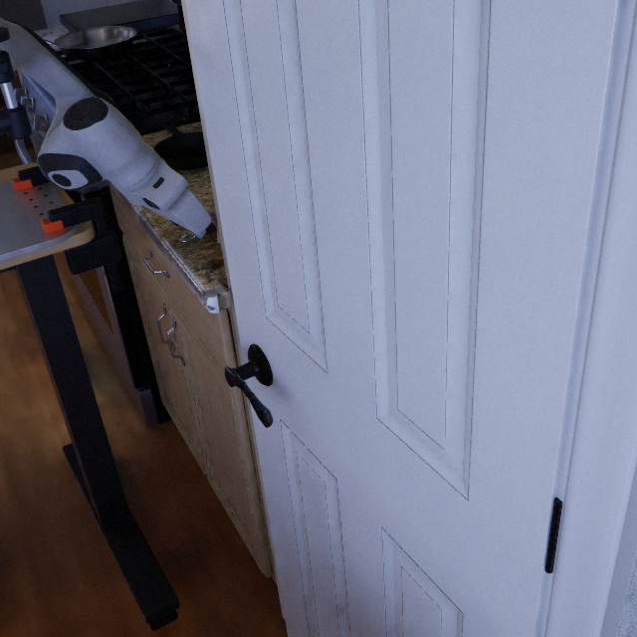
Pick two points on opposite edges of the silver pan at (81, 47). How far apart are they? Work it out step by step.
True size ≈ 21.9 cm
Edge pixels: (56, 47), (133, 39)
Size in the image = √((133 − 56)² + (47 − 39)²) = 77 px
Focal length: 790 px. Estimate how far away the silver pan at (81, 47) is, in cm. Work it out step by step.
Depth = focal length × true size ÷ size in the image = 790 × 21.9 ÷ 77 = 224.7 cm
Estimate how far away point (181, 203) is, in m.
1.283
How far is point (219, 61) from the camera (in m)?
0.903
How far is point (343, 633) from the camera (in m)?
1.305
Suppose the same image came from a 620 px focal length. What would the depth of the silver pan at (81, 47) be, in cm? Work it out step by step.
Depth = focal length × true size ÷ size in the image = 620 × 21.9 ÷ 77 = 176.3 cm
